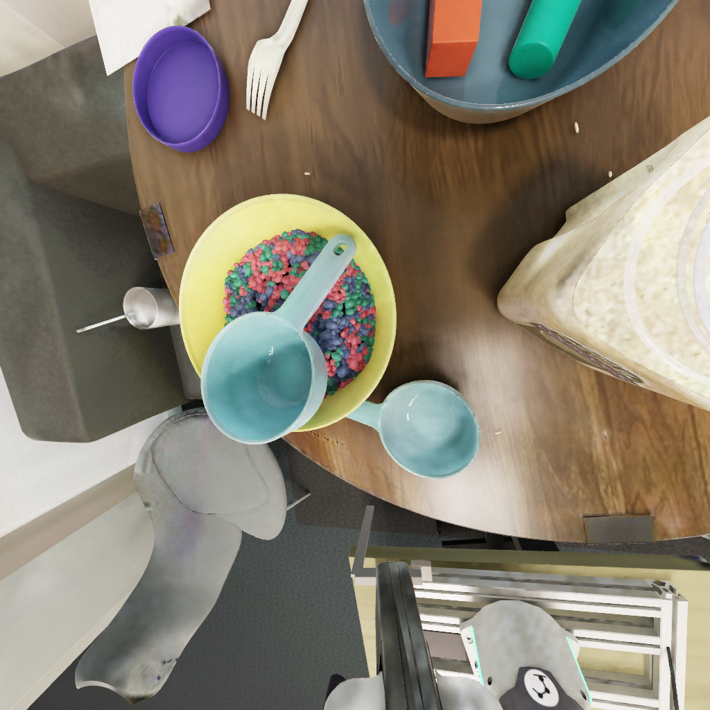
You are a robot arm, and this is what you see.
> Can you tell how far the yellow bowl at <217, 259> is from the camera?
23.0 cm.
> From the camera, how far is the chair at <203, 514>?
116.6 cm.
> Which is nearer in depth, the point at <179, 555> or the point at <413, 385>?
The point at <413, 385>.
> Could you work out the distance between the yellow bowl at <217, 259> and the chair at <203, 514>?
130.3 cm.
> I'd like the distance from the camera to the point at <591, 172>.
20.8 cm.
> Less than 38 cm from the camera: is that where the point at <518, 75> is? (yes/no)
Yes.
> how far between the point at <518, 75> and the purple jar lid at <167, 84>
30.8 cm.
